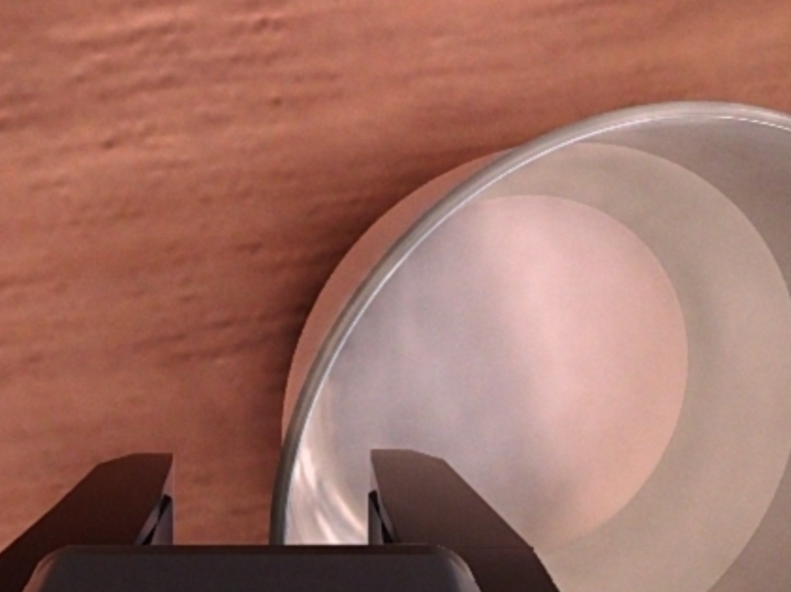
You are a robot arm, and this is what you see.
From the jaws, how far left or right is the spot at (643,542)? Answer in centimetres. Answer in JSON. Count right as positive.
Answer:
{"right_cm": 7.9}
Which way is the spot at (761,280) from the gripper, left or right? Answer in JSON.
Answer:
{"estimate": "right"}
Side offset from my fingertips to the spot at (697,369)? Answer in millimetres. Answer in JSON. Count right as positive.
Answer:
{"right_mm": 92}
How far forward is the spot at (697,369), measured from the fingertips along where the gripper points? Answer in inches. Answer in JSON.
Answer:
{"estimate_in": 2.1}
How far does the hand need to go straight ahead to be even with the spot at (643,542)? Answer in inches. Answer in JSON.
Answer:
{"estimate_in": 1.8}
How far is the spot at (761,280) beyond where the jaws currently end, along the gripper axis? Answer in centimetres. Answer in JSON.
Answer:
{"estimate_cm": 4.2}
